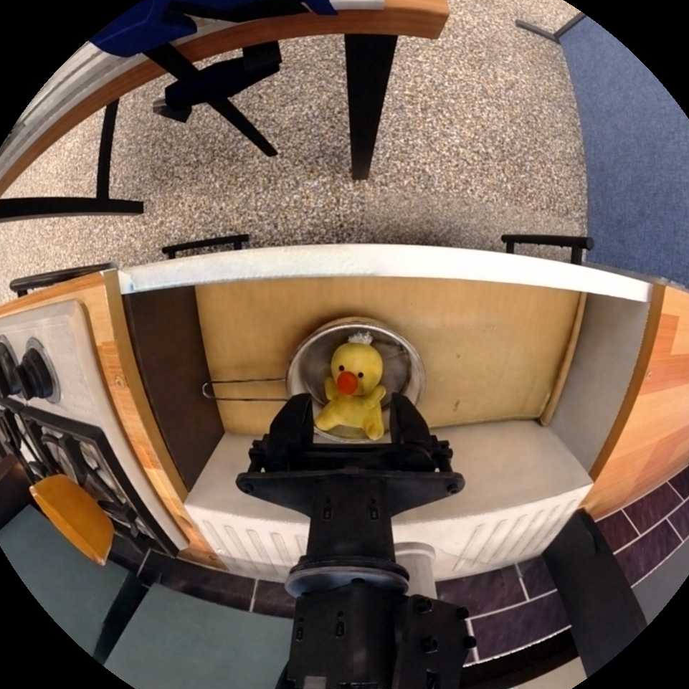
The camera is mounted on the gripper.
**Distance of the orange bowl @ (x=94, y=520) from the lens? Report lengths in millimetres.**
about 111 mm

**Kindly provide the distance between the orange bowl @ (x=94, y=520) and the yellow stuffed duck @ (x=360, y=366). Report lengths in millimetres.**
about 226 mm

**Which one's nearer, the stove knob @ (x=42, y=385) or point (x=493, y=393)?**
the stove knob @ (x=42, y=385)

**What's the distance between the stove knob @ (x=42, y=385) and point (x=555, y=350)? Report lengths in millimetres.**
about 397 mm

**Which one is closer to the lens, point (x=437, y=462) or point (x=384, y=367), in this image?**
point (x=437, y=462)

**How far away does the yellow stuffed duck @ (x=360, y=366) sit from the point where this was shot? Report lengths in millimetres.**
about 180 mm

